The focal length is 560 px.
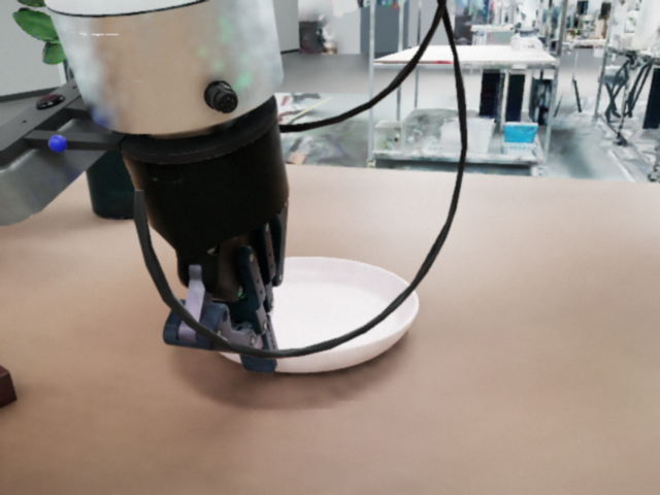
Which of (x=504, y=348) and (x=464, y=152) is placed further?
(x=504, y=348)

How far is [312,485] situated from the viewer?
30.0 centimetres

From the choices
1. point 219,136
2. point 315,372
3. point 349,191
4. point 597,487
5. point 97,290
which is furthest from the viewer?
point 349,191

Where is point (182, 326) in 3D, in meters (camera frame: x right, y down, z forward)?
(-0.072, 0.038, 0.271)

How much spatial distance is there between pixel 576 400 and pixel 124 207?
55.9 cm

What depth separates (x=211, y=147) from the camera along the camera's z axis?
9.11 inches

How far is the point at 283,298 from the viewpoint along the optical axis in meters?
0.489

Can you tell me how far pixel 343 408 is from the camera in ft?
1.177

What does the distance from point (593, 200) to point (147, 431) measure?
0.657 metres

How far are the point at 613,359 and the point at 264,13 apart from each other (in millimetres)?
345

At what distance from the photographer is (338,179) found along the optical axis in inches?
34.69

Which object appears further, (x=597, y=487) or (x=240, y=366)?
(x=240, y=366)

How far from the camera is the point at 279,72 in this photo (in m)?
0.243

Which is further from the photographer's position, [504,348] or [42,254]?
[42,254]

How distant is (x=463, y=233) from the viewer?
0.651 meters

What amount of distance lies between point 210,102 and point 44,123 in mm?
100

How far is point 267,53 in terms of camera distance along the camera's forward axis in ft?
0.745

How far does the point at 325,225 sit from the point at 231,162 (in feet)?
1.463

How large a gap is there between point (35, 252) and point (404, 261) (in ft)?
1.328

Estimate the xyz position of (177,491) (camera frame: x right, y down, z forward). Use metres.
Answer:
(-0.081, 0.130, 0.297)

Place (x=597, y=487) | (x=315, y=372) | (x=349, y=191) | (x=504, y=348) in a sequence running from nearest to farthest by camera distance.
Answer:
1. (x=597, y=487)
2. (x=315, y=372)
3. (x=504, y=348)
4. (x=349, y=191)

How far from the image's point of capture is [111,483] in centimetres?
30.3

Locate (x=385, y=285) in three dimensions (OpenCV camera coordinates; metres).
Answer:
(0.049, 0.033, 0.494)
